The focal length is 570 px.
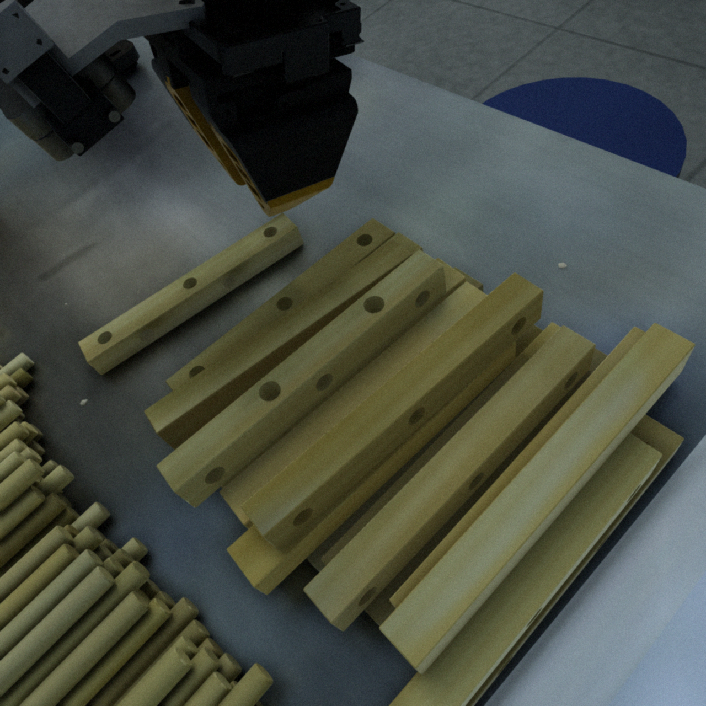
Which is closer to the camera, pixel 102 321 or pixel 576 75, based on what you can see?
pixel 102 321

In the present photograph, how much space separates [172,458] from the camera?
21.5 cm

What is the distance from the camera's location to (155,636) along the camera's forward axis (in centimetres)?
21.9

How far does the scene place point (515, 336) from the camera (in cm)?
23.1

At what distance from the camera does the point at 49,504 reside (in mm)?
252

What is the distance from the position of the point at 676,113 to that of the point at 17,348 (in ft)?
5.048

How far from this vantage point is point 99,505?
25.7 centimetres

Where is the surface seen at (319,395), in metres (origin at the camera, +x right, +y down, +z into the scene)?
(-0.014, 0.017, 0.234)

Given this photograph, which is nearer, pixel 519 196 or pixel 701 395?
pixel 701 395

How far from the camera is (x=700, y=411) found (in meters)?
0.234

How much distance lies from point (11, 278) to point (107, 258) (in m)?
0.067

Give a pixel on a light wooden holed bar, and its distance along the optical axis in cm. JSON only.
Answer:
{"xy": [242, 252], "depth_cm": 31.9}

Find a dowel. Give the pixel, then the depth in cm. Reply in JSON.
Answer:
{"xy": [56, 481], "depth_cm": 25.9}

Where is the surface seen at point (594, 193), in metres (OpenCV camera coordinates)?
(0.130, -0.086, 0.309)

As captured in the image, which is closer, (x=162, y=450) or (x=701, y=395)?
(x=701, y=395)

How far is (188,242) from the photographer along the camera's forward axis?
35.5cm

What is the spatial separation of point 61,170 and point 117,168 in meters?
0.049

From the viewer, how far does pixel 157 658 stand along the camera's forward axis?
0.216 m

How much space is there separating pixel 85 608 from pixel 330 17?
233 millimetres
